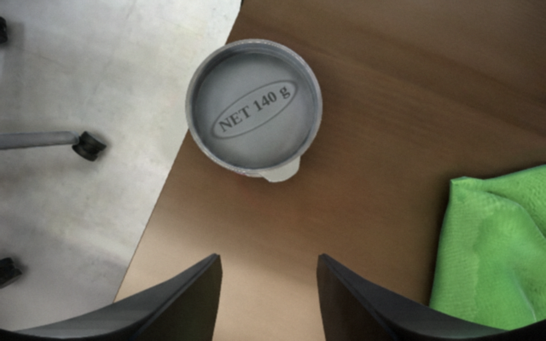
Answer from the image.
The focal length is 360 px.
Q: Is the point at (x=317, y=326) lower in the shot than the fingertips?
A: Yes.
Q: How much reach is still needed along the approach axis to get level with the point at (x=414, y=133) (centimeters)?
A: 11.3 centimeters from the fingertips.
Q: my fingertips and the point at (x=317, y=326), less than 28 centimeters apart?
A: Yes
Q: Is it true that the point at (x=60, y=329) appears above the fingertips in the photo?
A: No.
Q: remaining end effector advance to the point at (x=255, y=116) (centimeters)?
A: Still 7.7 centimeters.
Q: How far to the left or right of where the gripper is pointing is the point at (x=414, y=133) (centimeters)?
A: Around 9.2 centimeters to the right.
